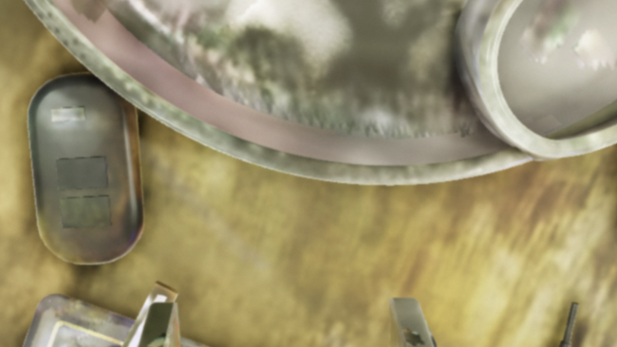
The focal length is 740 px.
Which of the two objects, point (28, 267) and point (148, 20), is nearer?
point (148, 20)

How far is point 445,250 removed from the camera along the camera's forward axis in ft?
0.955

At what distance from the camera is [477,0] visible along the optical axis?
0.830ft

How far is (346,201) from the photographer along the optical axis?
0.286 m

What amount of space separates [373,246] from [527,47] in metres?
0.093

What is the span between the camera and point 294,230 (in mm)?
288

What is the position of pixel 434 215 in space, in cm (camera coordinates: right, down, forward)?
(4.9, 1.6, 28.9)

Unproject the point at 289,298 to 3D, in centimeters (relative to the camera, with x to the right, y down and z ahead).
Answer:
(-0.8, 4.9, 29.2)

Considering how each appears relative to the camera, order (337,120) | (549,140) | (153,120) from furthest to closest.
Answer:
(153,120) → (337,120) → (549,140)

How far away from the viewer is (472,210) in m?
0.289

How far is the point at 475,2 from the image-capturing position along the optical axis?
25.5 centimetres

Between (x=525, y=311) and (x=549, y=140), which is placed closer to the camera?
(x=549, y=140)

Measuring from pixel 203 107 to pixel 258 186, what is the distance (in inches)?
2.12

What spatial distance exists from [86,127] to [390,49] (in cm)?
11.2

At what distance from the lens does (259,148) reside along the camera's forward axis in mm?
235

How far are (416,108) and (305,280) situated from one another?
0.082 meters

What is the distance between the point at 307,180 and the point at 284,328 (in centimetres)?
6.1

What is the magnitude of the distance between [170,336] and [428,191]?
14.3 centimetres

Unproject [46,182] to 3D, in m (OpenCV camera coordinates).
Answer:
(-0.096, 0.003, 0.268)

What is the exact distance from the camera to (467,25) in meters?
0.252

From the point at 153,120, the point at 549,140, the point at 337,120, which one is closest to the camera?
the point at 549,140

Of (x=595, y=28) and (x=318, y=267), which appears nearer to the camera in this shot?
(x=595, y=28)

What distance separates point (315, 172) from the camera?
23.8 cm
